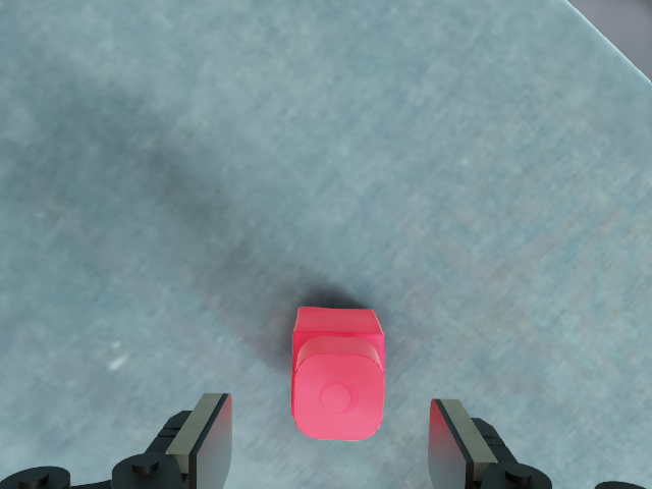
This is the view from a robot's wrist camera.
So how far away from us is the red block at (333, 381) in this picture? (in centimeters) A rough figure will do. Close to 17 cm.
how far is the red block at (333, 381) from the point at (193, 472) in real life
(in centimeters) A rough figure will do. Somewhere around 7 cm.
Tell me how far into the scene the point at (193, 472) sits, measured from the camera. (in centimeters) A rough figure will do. The depth is 11 cm.
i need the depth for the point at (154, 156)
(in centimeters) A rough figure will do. I'd estimate 22 cm.
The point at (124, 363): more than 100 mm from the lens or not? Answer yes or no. yes
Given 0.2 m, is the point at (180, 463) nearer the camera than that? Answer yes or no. yes
